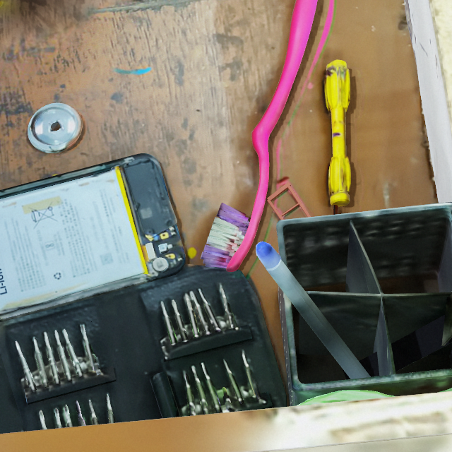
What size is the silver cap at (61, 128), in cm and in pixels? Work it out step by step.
Actual span: about 2.9 cm
Opposite edges: (28, 128), (81, 128)
Apparent span = 81 - 28 = 53 px
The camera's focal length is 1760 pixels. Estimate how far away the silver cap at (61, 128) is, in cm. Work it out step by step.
Distance from the camera = focal length * actual span / apparent span = 1760 * 2.9 / 53 = 96.3 cm
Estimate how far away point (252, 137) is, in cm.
94.1
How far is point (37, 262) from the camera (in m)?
0.916
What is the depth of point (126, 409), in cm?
88.4
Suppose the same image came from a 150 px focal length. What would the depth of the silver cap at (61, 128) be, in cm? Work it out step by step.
Distance from the camera = focal length * actual span / apparent span = 150 * 2.9 / 53 = 8.2 cm
